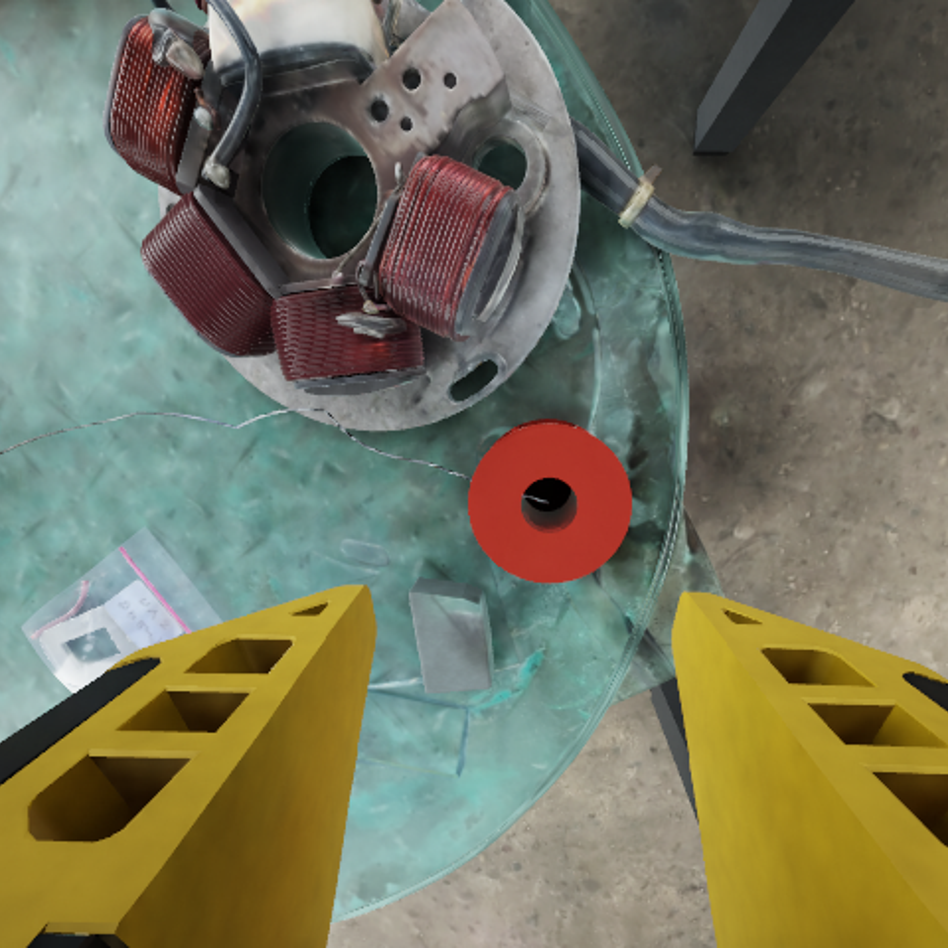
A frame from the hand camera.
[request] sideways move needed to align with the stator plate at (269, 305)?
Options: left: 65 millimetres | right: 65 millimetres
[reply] left: 65 millimetres
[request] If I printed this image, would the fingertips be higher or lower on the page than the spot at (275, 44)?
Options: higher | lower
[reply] lower
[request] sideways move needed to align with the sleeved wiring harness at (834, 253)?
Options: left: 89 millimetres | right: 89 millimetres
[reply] right: 89 millimetres
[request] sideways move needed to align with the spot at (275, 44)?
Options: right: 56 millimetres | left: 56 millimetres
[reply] left: 56 millimetres
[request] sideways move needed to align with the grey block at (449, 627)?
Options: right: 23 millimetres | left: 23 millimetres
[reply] left: 23 millimetres
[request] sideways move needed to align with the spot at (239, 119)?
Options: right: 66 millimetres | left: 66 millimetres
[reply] left: 66 millimetres
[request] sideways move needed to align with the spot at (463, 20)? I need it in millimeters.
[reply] Left: 15 millimetres.
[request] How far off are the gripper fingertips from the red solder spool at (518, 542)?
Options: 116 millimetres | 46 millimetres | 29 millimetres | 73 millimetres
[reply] 46 millimetres
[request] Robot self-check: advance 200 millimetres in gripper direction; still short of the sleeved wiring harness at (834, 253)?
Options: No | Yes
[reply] No
